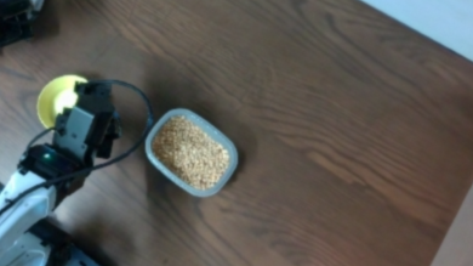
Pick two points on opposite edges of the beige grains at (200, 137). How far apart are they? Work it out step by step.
Actual size ≈ 5.8 cm
Edges: (191, 129), (215, 149)
Apparent size = √((215 - 191)² + (149 - 129)²) = 31 px
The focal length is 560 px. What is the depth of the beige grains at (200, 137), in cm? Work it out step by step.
Distance = focal length × actual size / apparent size = 560 × 5.8 / 31 = 104.8 cm
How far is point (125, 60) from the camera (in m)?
1.162
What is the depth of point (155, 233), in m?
1.033
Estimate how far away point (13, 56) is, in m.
1.179
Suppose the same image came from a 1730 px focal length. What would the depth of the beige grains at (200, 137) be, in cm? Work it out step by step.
Distance = focal length × actual size / apparent size = 1730 × 5.8 / 31 = 323.7 cm
